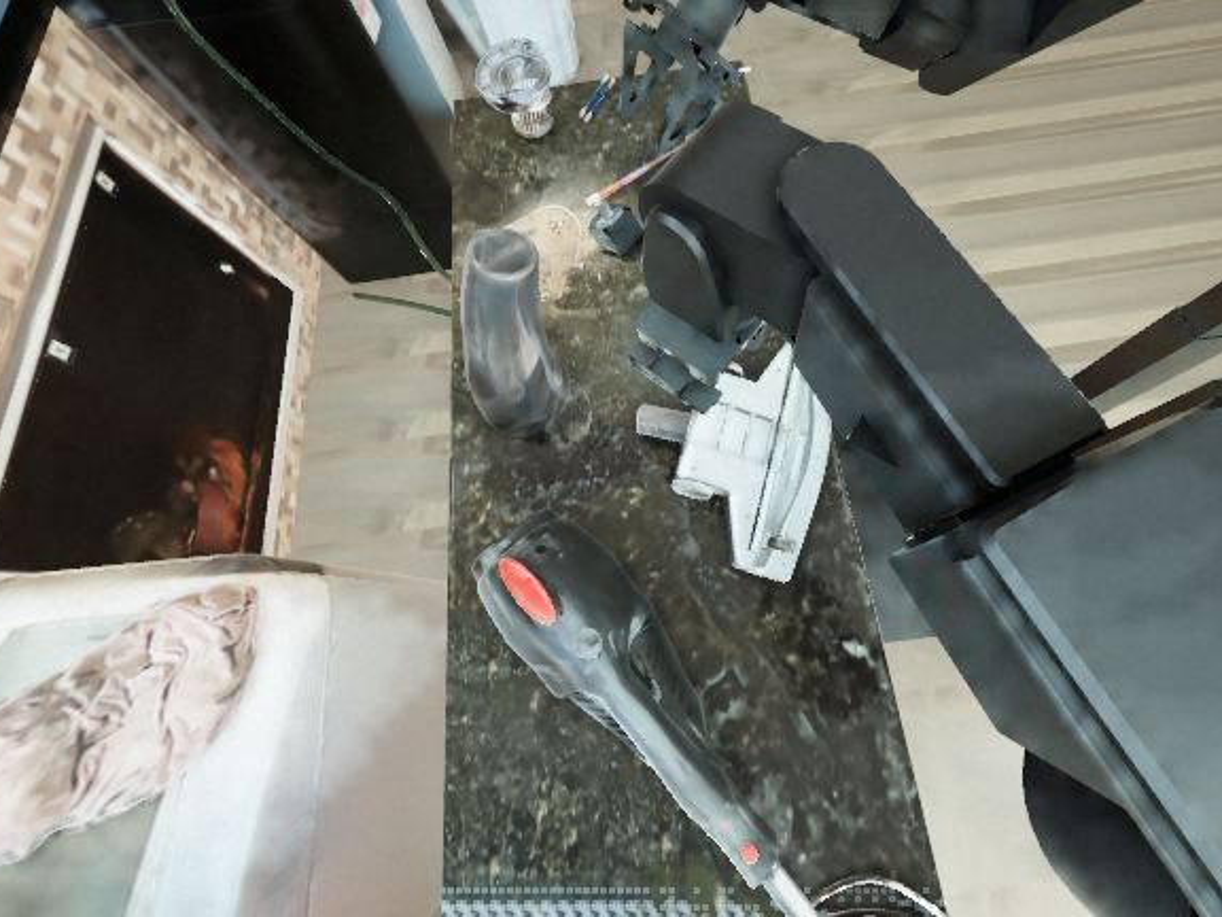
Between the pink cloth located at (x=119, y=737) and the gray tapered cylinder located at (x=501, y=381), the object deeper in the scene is the pink cloth.
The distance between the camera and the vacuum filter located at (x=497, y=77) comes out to 572 millimeters.
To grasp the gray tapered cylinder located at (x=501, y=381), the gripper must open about 72 millimeters.
